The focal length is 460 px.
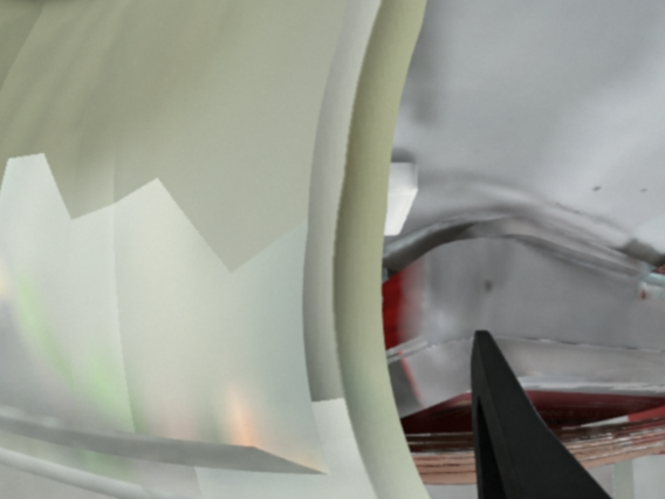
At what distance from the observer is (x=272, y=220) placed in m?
0.020

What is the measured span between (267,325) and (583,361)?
0.174 m

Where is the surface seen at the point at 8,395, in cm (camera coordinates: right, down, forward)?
(-2.8, 1.2, 3.2)

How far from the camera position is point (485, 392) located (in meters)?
0.084

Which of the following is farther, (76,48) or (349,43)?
(76,48)

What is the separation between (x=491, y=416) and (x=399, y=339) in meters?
0.089

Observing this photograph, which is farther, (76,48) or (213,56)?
(76,48)

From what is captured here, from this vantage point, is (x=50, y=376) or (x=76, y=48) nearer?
(x=50, y=376)

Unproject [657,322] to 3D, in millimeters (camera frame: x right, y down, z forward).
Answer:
(155, 37, 179)

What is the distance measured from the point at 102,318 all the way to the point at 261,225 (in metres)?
0.018

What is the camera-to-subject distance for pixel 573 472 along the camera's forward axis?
2.21 inches

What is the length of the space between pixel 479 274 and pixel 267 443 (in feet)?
0.435

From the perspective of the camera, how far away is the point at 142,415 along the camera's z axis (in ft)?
0.086

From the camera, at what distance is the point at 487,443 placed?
0.298 feet

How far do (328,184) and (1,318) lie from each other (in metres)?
0.036

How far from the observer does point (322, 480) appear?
18 mm

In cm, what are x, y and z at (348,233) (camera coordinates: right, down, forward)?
(0.1, -0.1, 2.0)

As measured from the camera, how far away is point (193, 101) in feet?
0.100

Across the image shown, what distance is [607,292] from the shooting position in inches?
6.38

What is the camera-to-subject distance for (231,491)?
0.022 metres
